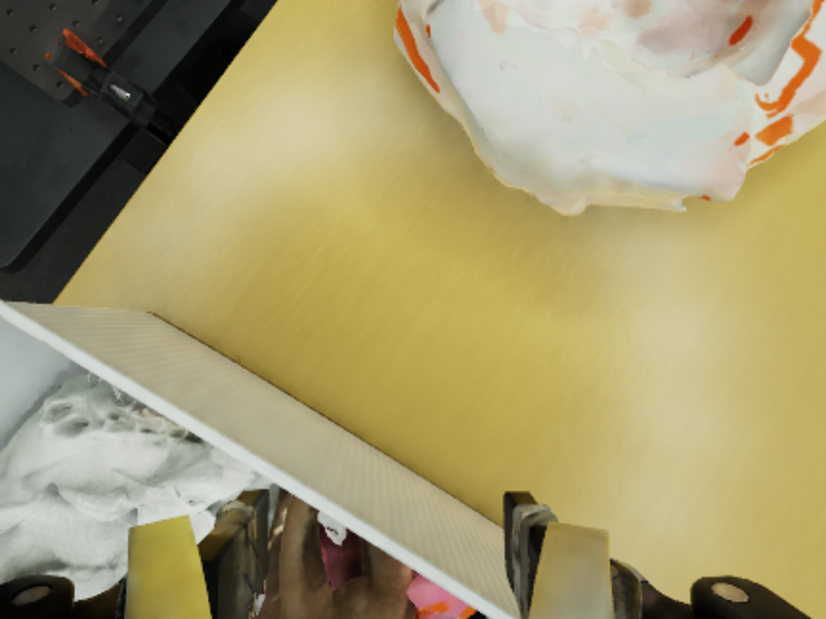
you're the gripper. is the white plastic bag at (x=566, y=67) less than 40 cm from your fingertips?
yes
I'm trying to aim at the spot at pixel (x=587, y=346) — tell me the sideways and up/down shift. Give it in centimeters. No need to be exact.
right: 15 cm and up: 3 cm
Tell the distance of the fingers tips to the spot at pixel (x=257, y=211). Give it in centimeters. No need to be exact.
about 29 cm
The spot at pixel (x=777, y=226): how do the jaws need to move on all three axes to get there? Give it in centimeters. No need to be exact.
right: 32 cm, up: 12 cm and forward: 25 cm
if the hand moves 11 cm straight ahead, does it still fall short of the spot at pixel (x=587, y=346)
yes
